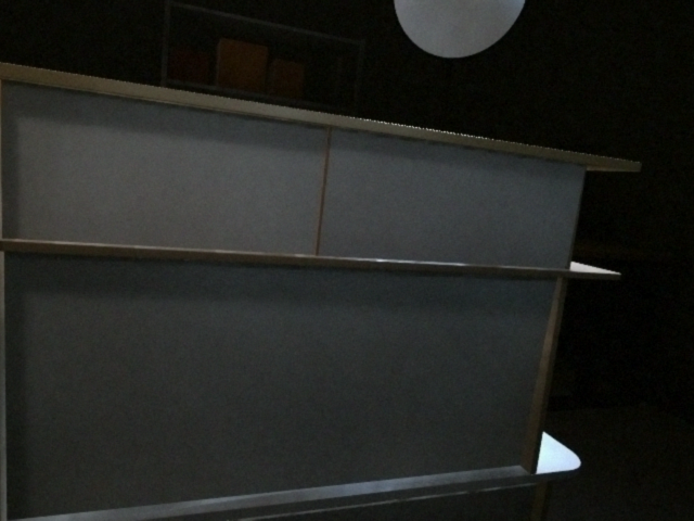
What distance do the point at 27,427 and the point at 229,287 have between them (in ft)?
0.715

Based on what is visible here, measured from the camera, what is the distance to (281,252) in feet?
1.585

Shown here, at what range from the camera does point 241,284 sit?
18.87 inches

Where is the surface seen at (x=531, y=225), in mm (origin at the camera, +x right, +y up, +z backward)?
(212, 41, -583)

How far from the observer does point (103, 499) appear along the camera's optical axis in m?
0.472

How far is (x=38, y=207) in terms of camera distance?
399 millimetres

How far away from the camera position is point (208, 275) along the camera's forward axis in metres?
0.466

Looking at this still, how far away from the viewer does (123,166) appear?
41.7 cm

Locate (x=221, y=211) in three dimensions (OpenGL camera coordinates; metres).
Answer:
(-0.116, 0.046, -0.455)

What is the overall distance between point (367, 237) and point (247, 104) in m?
0.174

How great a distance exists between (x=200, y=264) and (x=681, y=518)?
5.846 feet

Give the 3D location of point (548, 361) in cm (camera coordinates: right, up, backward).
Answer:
(24.8, -12.5, -62.9)

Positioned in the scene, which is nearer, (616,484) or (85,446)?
(85,446)

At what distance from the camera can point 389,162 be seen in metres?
0.504

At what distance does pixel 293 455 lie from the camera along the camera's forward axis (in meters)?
0.538

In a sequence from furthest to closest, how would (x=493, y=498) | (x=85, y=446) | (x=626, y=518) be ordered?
(x=626, y=518), (x=493, y=498), (x=85, y=446)

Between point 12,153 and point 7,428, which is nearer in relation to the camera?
point 12,153

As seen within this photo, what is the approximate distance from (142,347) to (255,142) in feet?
0.717

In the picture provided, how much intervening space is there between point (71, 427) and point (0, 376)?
0.262 ft

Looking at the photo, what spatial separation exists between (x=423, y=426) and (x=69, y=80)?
50.4 centimetres

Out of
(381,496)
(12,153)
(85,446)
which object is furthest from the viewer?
(381,496)

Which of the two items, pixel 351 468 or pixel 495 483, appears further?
pixel 495 483

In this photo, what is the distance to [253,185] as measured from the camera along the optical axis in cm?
46.1
